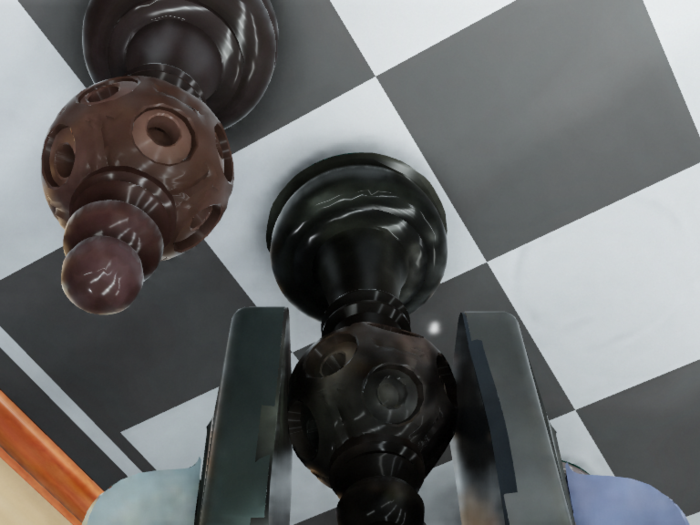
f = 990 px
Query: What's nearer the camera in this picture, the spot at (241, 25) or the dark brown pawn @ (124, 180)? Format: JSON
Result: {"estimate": "dark brown pawn @ (124, 180)"}
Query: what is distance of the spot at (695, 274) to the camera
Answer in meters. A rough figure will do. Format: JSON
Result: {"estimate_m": 0.17}
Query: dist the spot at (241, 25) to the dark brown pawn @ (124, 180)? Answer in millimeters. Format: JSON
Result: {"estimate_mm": 44}
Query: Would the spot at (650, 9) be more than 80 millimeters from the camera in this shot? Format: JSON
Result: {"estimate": true}
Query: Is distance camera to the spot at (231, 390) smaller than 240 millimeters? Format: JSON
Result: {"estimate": true}
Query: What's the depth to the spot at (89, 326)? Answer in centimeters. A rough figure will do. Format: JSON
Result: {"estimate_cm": 18}
